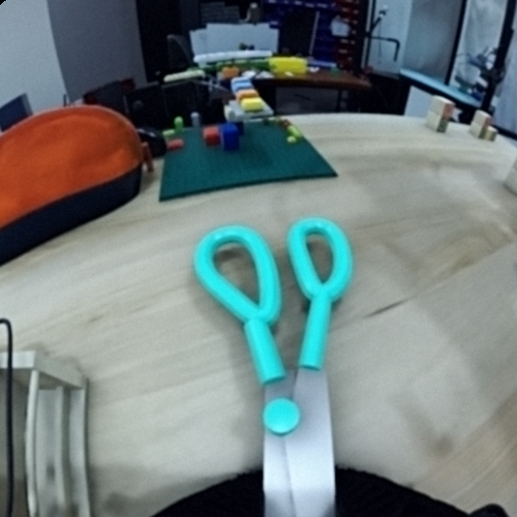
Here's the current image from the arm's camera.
Operator: Estimate how far the green toy brick baseplate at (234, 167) sits to the left or right of the gripper tips.
1) right 43 millimeters
2) left 43 millimeters
Robot: 2
Operator: Suppose you drive the end effector forward by 70 millimeters. Would you still come up short of the green toy brick baseplate?
1) No
2) Yes
Robot: 2
Operator: Which one, up or down in the camera frame, makes the tool point straight at the green toy brick baseplate?
1) up
2) down
Robot: 1
